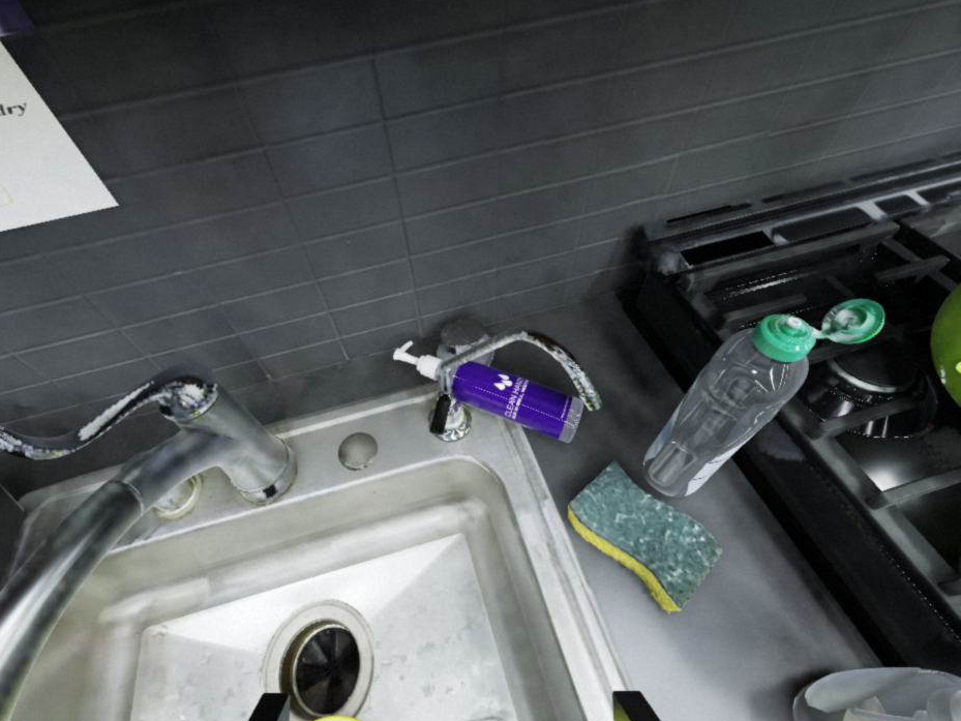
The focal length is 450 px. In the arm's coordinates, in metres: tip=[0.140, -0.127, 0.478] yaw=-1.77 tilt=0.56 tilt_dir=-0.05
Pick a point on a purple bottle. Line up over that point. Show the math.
Purple bottle: pixel (472, 381)
Spot straight below the gripper: (474, 692)
Error right in the image ~ 0.016 m
Error up in the image ~ 0.253 m
Image right, in the arm's axes = (cos(yaw), sin(yaw)) = (cos(-1.77), sin(-1.77)) = (-0.198, -0.980)
Image up, in the arm's axes = (-sin(yaw), cos(yaw)) = (0.980, -0.198)
Move = error right * image right + error up * image up = 0.016 * (-0.198, -0.980) + 0.253 * (0.980, -0.198) = (0.245, -0.066) m
Target = tip + move = (0.140, -0.127) + (0.245, -0.066) = (0.385, -0.193) m
Distance to move = sqrt(0.245**2 + (-0.066)**2) = 0.254 m
Already lined up (within 0.02 m)? 0.254 >= 0.02, so no
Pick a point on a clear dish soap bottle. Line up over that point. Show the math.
Clear dish soap bottle: pixel (749, 368)
Spot straight below the gripper: (474, 692)
Error right in the image ~ 0.191 m
Error up in the image ~ 0.161 m
Image right, in the arm's axes = (cos(yaw), sin(yaw)) = (cos(-1.77), sin(-1.77)) = (-0.198, -0.980)
Image up, in the arm's axes = (-sin(yaw), cos(yaw)) = (0.980, -0.198)
Move = error right * image right + error up * image up = 0.191 * (-0.198, -0.980) + 0.161 * (0.980, -0.198) = (0.120, -0.219) m
Target = tip + move = (0.140, -0.127) + (0.120, -0.219) = (0.260, -0.346) m
Distance to move = sqrt(0.120**2 + (-0.219)**2) = 0.250 m
Already lined up (within 0.02 m)? 0.250 >= 0.02, so no
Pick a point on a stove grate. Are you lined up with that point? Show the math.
Stove grate: pixel (880, 513)
Spot straight below the gripper: (474, 692)
Error right in the image ~ 0.304 m
Error up in the image ~ 0.101 m
Image right, in the arm's axes = (cos(yaw), sin(yaw)) = (cos(-1.77), sin(-1.77)) = (-0.198, -0.980)
Image up, in the arm's axes = (-sin(yaw), cos(yaw)) = (0.980, -0.198)
Move = error right * image right + error up * image up = 0.304 * (-0.198, -0.980) + 0.101 * (0.980, -0.198) = (0.039, -0.318) m
Target = tip + move = (0.140, -0.127) + (0.039, -0.318) = (0.179, -0.445) m
Distance to move = sqrt(0.039**2 + (-0.318)**2) = 0.320 m
Lined up (within 0.02 m)? 0.320 >= 0.02, so no
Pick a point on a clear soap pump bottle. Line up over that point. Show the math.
Clear soap pump bottle: pixel (872, 709)
Spot straight below the gripper: (474, 692)
Error right in the image ~ 0.234 m
Error up in the image ~ -0.007 m
Image right, in the arm's axes = (cos(yaw), sin(yaw)) = (cos(-1.77), sin(-1.77)) = (-0.198, -0.980)
Image up, in the arm's axes = (-sin(yaw), cos(yaw)) = (0.980, -0.198)
Move = error right * image right + error up * image up = 0.234 * (-0.198, -0.980) + (-0.007) * (0.980, -0.198) = (-0.053, -0.228) m
Target = tip + move = (0.140, -0.127) + (-0.053, -0.228) = (0.087, -0.355) m
Distance to move = sqrt((-0.053)**2 + (-0.228)**2) = 0.234 m
Already lined up (within 0.02 m)? 0.234 >= 0.02, so no
